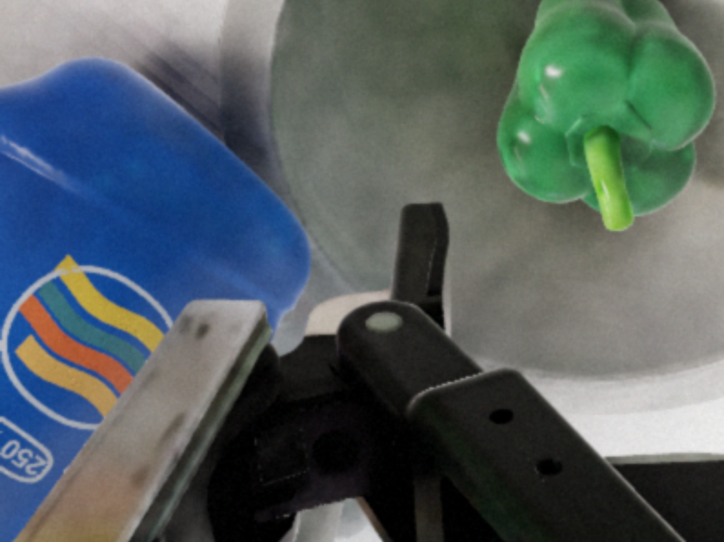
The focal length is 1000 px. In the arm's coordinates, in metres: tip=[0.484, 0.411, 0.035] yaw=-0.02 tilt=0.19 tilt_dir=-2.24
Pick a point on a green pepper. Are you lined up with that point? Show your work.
Green pepper: at (599, 95)
Going straight down, the gripper lands at: (610, 104)
Gap right in the picture ≈ -0.002 m
Gap up in the picture ≈ 0.002 m
Picture right, in the arm's axes = (cos(yaw), sin(yaw)) = (cos(-0.02), sin(-0.02)) = (1.000, -0.020)
Picture up, in the arm's axes = (-sin(yaw), cos(yaw)) = (0.020, 1.000)
Move = gap right × picture right + gap up × picture up = -0.002 × (1.000, -0.020) + 0.002 × (0.020, 1.000) = (-0.002, 0.002) m
Target = tip + move = (0.484, 0.411) + (-0.002, 0.002) = (0.482, 0.413) m
Distance to move = √((-0.002)² + 0.002²) = 0.003 m
Lined up (within 0.02 m)? 0.003 < 0.02, so yes
